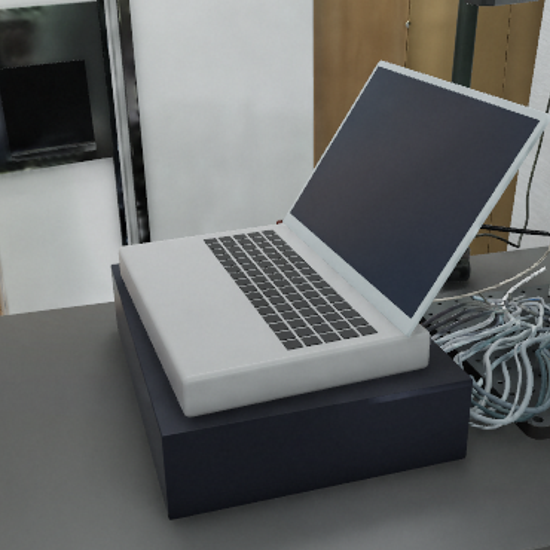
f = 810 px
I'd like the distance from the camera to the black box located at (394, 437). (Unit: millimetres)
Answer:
772mm
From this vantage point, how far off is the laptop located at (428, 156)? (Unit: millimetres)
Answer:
847mm
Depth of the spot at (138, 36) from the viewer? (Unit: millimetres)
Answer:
1867mm
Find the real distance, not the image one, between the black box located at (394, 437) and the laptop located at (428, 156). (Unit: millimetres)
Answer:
292mm
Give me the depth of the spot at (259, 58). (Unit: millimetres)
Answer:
2015mm
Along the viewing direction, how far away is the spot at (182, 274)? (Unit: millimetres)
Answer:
909mm
